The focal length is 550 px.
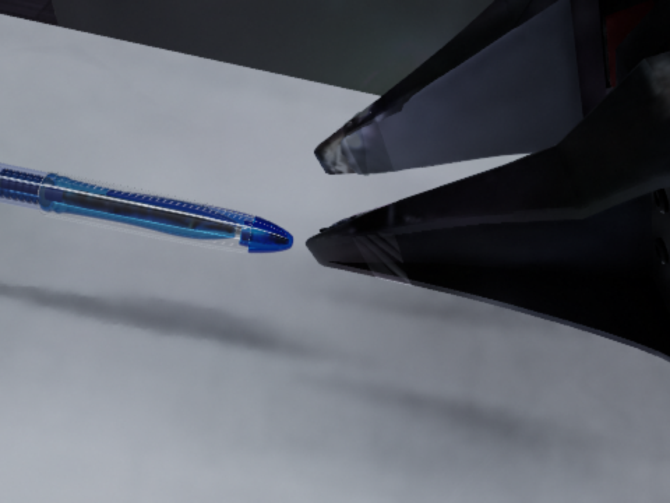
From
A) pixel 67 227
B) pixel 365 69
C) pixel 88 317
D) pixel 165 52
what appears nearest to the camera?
pixel 88 317

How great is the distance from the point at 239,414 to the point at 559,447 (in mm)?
109

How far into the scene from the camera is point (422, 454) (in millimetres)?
177

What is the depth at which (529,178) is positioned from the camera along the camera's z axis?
0.102 metres

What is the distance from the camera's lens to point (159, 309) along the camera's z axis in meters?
0.188

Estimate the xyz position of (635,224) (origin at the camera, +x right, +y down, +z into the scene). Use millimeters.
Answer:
(60, -5, 112)

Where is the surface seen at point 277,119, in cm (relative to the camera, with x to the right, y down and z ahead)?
(-2.8, -6.4, 26.5)

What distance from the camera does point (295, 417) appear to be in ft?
0.575

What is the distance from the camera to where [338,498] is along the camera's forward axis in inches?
6.42

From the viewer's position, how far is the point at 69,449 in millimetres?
154

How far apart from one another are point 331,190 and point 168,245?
0.250ft

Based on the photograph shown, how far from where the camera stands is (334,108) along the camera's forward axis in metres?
0.280

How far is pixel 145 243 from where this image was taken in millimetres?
203

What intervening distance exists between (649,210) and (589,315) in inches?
0.99

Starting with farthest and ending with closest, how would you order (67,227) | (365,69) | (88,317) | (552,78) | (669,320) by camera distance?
1. (365,69)
2. (67,227)
3. (88,317)
4. (552,78)
5. (669,320)

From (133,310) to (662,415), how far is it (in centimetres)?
19.5

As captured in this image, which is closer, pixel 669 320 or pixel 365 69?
pixel 669 320

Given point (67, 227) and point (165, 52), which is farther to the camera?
point (165, 52)

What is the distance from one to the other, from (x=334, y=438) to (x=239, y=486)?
0.108 feet

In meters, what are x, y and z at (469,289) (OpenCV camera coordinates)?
(0.031, 0.009, 0.127)

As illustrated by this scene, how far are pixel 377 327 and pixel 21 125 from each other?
0.559 feet

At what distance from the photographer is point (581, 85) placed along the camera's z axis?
14.2 centimetres

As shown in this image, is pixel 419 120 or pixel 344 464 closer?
pixel 419 120
